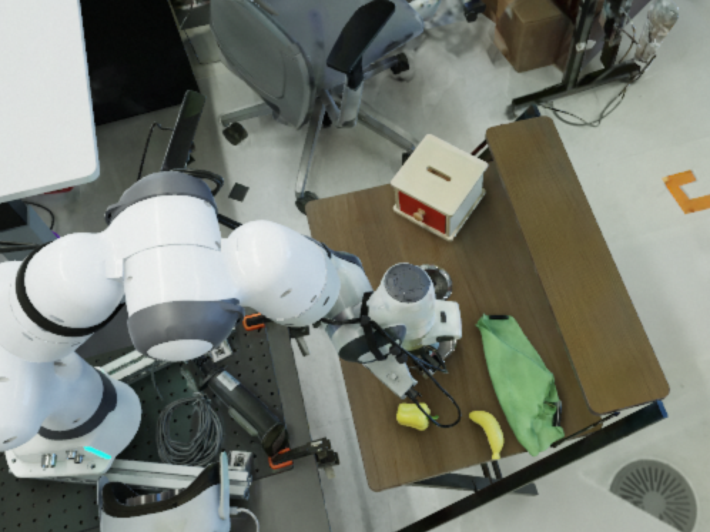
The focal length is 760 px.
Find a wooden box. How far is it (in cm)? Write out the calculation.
Position in the image: (446, 169)
Opposite edges: (417, 224), (459, 148)
Size in pixels = sqrt((459 - 417)^2 + (224 - 148)^2) = 87 px
Physical size ≈ 18.3 cm
Depth = focal length * physical size / size in pixels = 760 * 18.3 / 87 = 159.9 cm
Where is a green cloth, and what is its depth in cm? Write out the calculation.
Position in the image: (531, 424)
Opposite edges: (496, 315), (549, 446)
Size in pixels = sqrt((549 - 496)^2 + (446 - 315)^2) = 141 px
Physical size ≈ 26.6 cm
Depth = focal length * physical size / size in pixels = 760 * 26.6 / 141 = 143.4 cm
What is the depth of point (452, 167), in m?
1.56
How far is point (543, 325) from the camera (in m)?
1.51
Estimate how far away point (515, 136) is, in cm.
158.1
